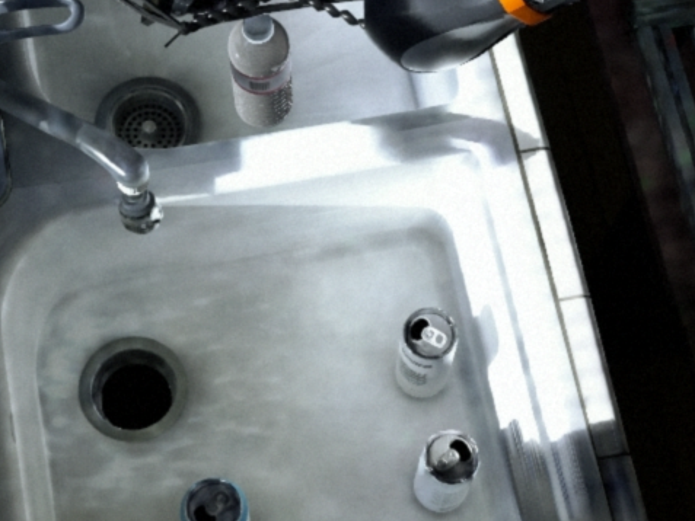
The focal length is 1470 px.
Please compare the silver faucet spout near (127, 163) and the silver can near (445, 491) and say which is nearer to the camera.
Answer:
the silver faucet spout
Which has more distance from the camera: pixel (311, 144) or pixel (595, 31)?
Answer:
pixel (595, 31)
Range to pixel (382, 412)?
Answer:
approximately 5.2 ft
How much distance separates the camera from pixel (40, 299)?
Answer:
approximately 5.0 ft
Give the 3D distance separating the silver faucet spout near (127, 163) and pixel (595, 31).
Answer:
approximately 2.4 ft
For the log: distance between pixel (311, 144) and the silver can near (445, 491)?
Answer:
approximately 1.2 ft
